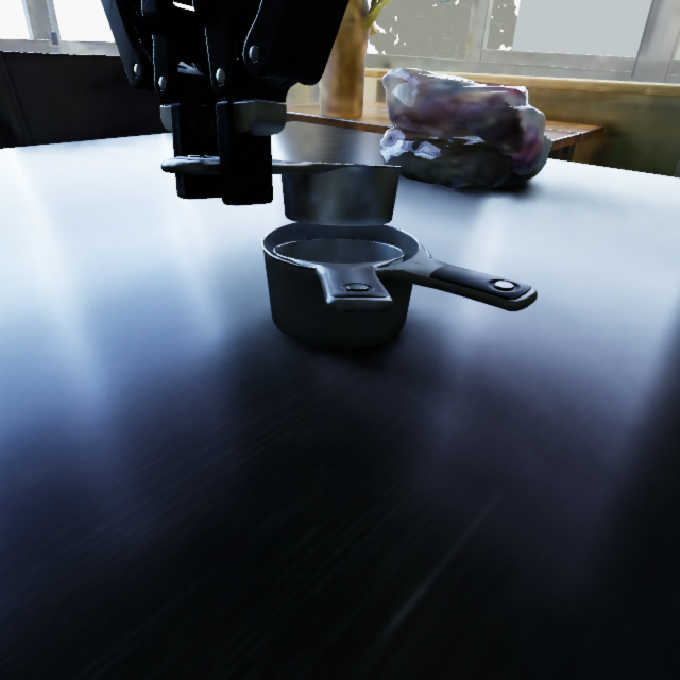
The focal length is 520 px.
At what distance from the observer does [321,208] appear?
0.25m

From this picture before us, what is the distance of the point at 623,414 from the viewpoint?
0.23m

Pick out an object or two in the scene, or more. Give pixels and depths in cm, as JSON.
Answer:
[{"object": "metal measuring cup", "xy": [357, 186], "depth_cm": 24.6}]

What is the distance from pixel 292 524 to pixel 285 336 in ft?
0.42

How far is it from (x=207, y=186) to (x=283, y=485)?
0.13 m

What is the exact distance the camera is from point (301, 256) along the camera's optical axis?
0.31 m

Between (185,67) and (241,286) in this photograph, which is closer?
(185,67)

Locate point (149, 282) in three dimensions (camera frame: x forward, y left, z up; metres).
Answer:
(0.342, 0.126, 0.038)

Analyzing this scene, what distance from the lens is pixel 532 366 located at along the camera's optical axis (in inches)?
10.41

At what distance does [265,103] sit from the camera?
188 millimetres

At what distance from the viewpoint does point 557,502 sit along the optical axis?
18.4cm

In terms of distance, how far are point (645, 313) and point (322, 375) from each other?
0.703ft

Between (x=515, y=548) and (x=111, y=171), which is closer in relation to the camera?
(x=515, y=548)

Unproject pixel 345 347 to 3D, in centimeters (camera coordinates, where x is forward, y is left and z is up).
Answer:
(27.1, -0.3, -0.4)

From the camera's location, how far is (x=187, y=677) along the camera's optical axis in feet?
0.42

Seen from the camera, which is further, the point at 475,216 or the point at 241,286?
the point at 475,216

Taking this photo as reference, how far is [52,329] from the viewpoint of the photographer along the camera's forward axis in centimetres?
28.1

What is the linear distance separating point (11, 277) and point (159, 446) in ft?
0.71
